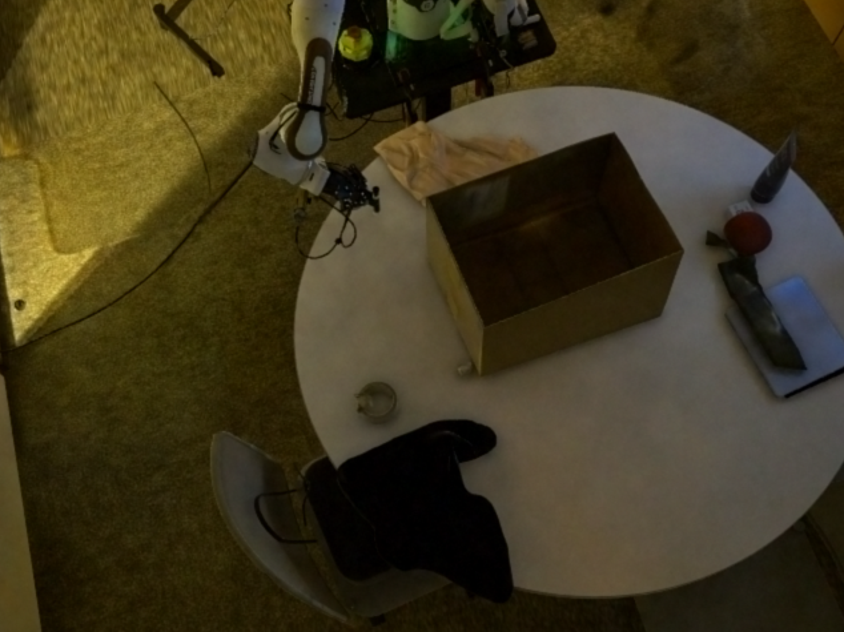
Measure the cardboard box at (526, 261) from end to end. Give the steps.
Actual size ≈ 51.2 cm
Opposite edges: (443, 291), (662, 214)
Apparent size = √((662 − 443)² + (291 − 214)²) = 232 px
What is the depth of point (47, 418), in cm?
298.1
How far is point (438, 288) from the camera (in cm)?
212.4
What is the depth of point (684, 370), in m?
1.962
